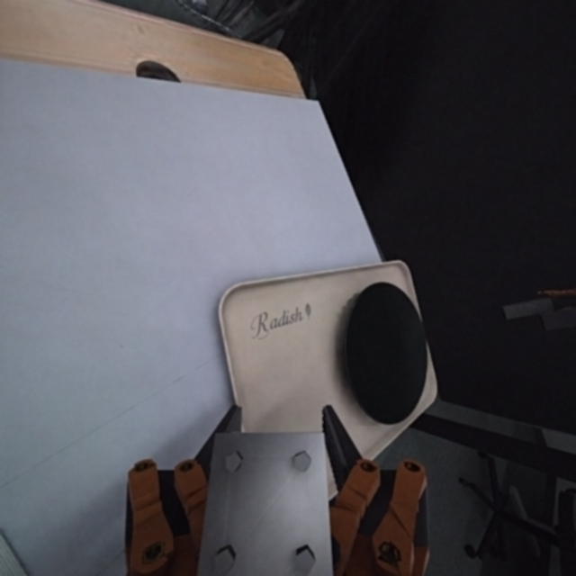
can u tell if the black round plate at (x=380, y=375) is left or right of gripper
right
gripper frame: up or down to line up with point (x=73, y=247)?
up
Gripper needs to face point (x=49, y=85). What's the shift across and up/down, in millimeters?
201mm to the left and 272mm up
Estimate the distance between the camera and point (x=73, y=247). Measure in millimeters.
189mm
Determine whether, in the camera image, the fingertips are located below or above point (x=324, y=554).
above
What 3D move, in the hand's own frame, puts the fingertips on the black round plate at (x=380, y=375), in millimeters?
145mm to the right, 24mm down and 177mm forward
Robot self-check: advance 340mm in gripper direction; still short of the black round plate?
no
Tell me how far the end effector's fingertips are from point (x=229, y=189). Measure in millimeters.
248mm
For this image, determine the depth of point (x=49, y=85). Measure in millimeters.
198mm
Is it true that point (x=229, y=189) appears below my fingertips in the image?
no
